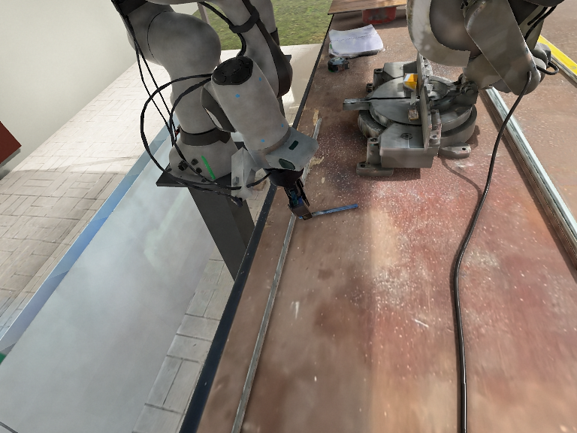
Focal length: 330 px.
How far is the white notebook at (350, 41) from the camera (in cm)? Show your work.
Real span ≈ 20.9 cm
Endpoints: (329, 44), (380, 38)
Span in pixels = √((380 − 329)² + (44 − 38)²) = 51 px
Distance from the camera = focal length × real span ÷ span in pixels = 330 × 20.9 ÷ 51 = 135.2 cm
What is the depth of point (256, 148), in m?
0.574
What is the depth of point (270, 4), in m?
1.155
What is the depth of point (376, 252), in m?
0.680
